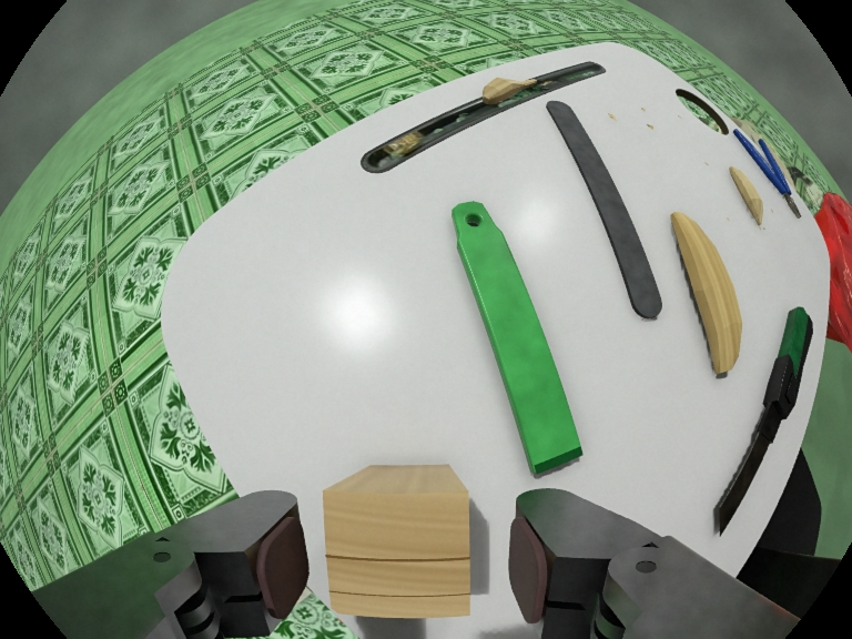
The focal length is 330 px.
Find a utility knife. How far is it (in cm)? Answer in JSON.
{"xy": [777, 388], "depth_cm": 17.4}
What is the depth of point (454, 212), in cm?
22.9
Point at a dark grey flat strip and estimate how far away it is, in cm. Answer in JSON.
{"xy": [631, 257], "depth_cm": 22.6}
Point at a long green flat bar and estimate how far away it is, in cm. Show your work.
Position in the image: (523, 368)
Edges: (489, 340), (540, 323)
Apparent span = sqrt((540 - 489)**2 + (340 - 323)**2) = 54 px
Actual span ~ 3.4 cm
Depth = focal length * actual span / apparent span = 330 * 3.4 / 54 = 20.8 cm
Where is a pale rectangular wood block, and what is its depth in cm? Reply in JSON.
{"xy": [403, 574], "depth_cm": 8.5}
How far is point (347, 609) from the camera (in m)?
0.079
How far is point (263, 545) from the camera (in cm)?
6.8
